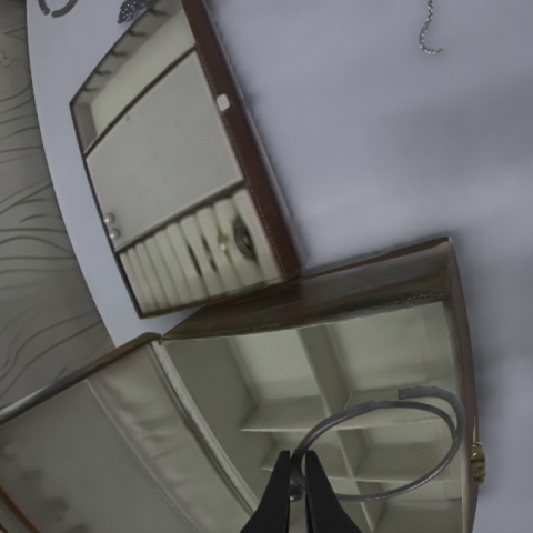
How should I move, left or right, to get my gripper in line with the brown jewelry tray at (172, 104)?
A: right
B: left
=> B: left
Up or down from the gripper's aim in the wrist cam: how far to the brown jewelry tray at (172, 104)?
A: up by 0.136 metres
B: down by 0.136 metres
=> A: up by 0.136 metres
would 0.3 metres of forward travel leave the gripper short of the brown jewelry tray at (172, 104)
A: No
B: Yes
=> A: No
